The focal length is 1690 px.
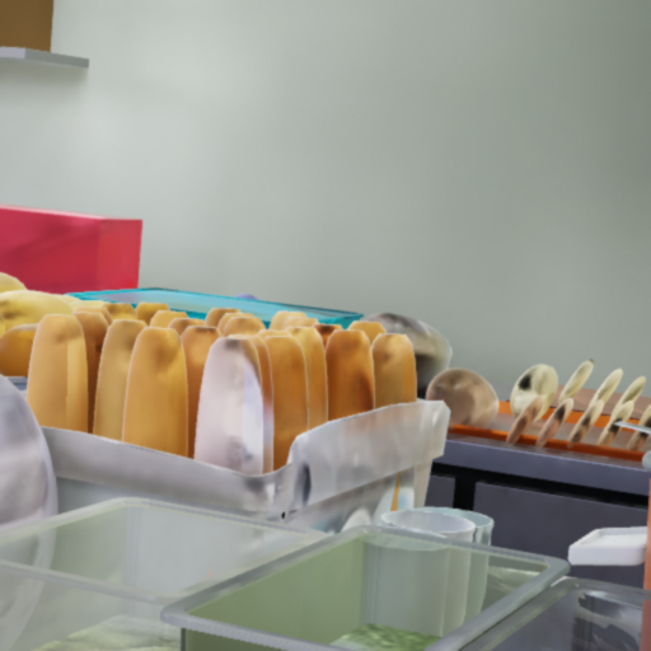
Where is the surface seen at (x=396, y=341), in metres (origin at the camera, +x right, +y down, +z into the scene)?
(0.065, 0.015, 1.564)

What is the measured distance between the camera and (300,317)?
5.403 ft

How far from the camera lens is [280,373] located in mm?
1427

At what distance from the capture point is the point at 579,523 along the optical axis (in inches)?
103.46

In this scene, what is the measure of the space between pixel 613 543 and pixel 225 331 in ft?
1.359

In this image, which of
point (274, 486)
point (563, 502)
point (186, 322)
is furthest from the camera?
point (563, 502)

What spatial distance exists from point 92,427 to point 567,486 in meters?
1.324

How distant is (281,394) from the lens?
1426 millimetres

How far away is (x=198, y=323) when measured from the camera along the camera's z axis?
4.926 ft

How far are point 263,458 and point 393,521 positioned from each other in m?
0.160

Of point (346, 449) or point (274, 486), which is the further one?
point (346, 449)

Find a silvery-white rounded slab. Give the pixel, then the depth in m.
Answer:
(238,384), 1.339 m

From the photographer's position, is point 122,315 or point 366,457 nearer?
point 366,457

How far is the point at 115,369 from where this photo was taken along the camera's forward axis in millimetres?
1441

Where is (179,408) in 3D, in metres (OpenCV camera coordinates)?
(-0.120, 0.069, 1.396)

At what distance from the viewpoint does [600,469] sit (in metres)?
2.606

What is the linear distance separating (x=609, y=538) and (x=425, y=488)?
0.933 feet

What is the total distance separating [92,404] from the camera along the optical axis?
1.483m
